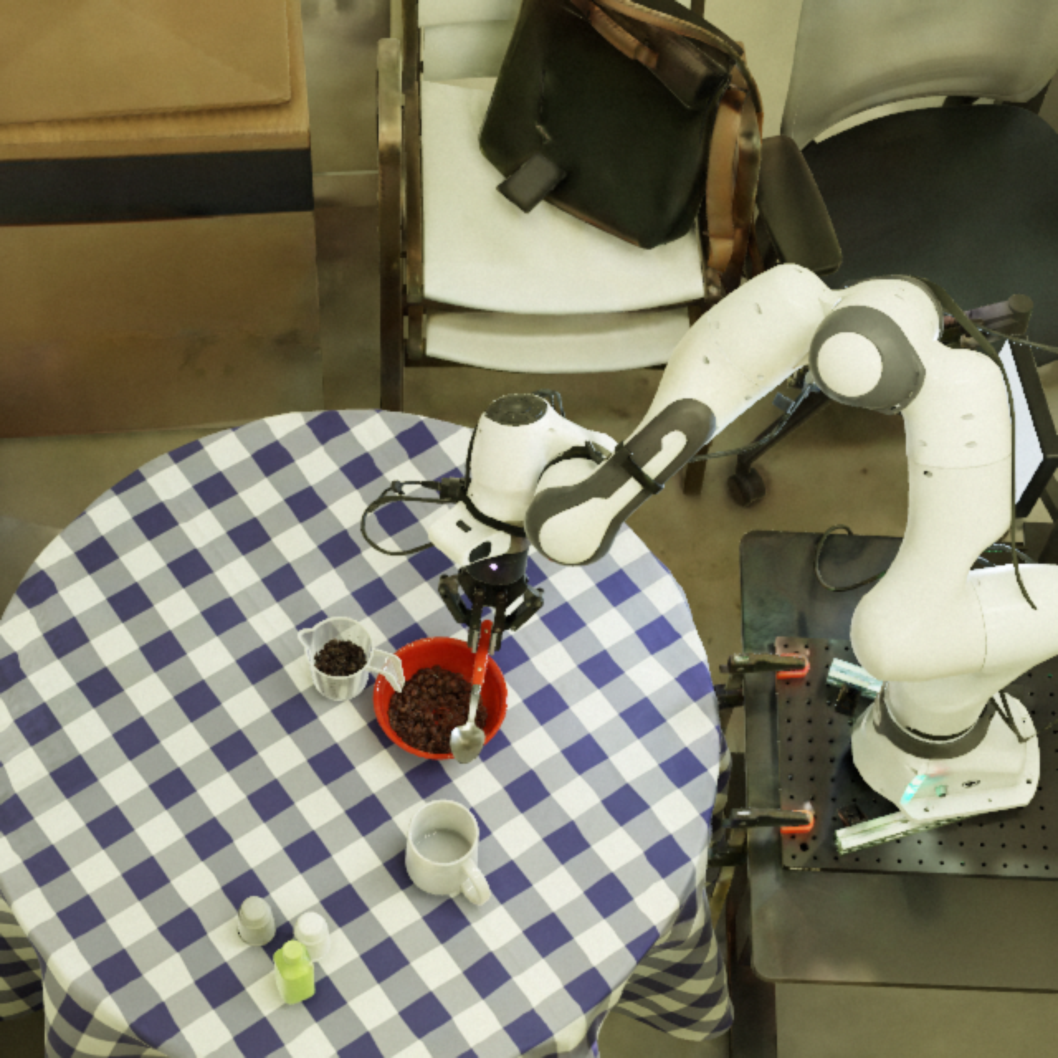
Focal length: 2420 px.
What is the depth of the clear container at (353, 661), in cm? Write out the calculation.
Real size ~ 9.6 cm
Edges: (338, 616), (363, 689)
Size in pixels = sqrt((363 - 338)**2 + (689 - 616)**2) = 77 px
Depth = focal length * real size / size in pixels = 2420 * 9.6 / 77 = 301.7 cm
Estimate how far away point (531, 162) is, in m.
3.57
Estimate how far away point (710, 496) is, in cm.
401.0
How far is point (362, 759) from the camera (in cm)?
294.8
